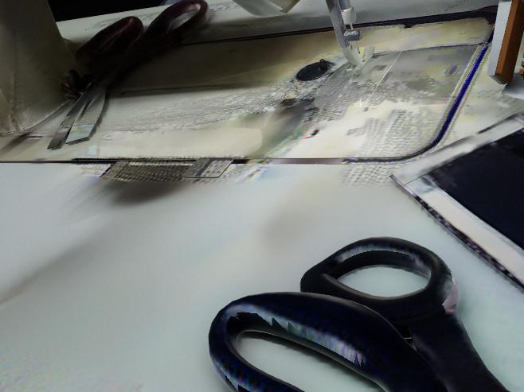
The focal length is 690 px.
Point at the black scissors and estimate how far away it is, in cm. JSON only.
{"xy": [322, 324], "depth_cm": 24.2}
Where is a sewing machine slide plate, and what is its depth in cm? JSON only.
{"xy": [420, 69], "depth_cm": 41.9}
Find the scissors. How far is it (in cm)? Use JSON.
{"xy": [138, 48], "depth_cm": 59.3}
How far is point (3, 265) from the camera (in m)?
0.375
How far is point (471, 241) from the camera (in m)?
0.272
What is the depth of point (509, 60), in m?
0.332
